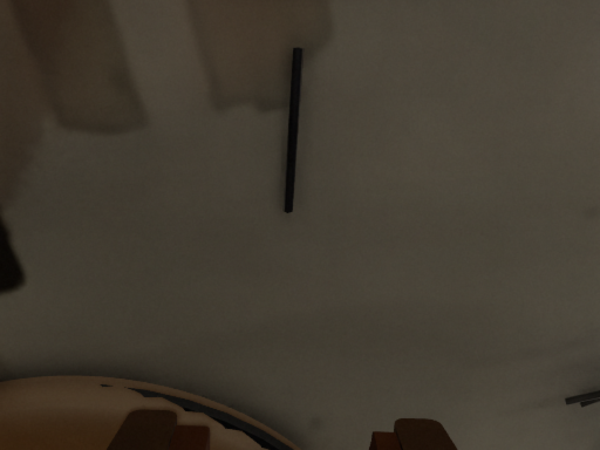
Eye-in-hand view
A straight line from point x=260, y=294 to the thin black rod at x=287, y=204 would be 2.1 cm long.
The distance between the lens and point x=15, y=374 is 14.0 cm.
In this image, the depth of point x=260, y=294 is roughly 13.3 cm.
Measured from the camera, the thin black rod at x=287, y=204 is 12.3 cm away.
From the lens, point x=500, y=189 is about 12.5 cm away.
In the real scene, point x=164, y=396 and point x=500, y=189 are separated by 7.7 cm, point to point.
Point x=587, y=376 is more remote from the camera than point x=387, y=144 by 2.2 cm.
